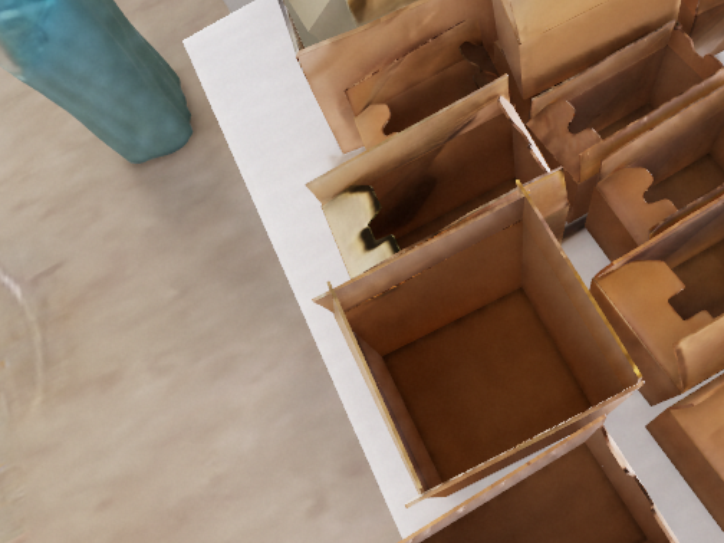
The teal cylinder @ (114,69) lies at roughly 144.4 cm from the camera.
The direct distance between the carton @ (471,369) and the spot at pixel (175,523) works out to 95.8 cm.
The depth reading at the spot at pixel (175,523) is 145.4 cm.
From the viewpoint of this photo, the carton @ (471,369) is 78.1 cm away.
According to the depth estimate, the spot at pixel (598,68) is 68.7 cm from the camera.
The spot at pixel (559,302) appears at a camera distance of 63.6 cm.
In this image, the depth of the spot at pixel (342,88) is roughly 77.8 cm.
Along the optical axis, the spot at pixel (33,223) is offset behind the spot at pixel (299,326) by 27.0 cm.
